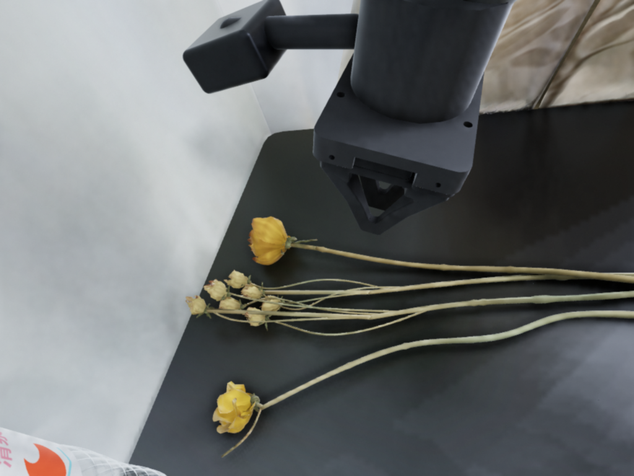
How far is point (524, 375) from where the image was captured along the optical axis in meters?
0.226

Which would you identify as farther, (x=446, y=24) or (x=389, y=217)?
(x=389, y=217)

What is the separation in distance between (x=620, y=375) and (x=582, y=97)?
26.0 cm

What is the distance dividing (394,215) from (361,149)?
81 mm

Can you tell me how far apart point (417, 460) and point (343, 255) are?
0.482 ft

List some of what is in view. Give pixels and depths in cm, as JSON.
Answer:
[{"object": "open yellow dried rose stem", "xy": [233, 406], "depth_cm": 23.6}, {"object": "beige spray rose stem", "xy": [217, 289], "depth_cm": 28.1}]

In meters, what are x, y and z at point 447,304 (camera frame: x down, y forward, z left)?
(0.045, 0.256, -0.088)

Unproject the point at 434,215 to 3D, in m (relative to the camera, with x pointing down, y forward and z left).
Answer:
(-0.019, 0.319, -0.099)

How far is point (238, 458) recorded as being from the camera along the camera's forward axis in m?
0.237

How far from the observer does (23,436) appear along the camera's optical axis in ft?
0.485

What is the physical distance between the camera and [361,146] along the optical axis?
151 millimetres

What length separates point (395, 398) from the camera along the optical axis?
0.236 metres

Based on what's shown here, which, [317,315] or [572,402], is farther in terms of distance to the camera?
[317,315]

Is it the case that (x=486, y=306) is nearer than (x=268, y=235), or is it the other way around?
(x=486, y=306)

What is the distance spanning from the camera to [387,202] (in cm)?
25.8

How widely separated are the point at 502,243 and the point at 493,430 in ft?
0.438

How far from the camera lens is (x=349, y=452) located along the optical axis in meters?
0.224

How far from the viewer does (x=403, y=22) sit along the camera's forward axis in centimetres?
13.2
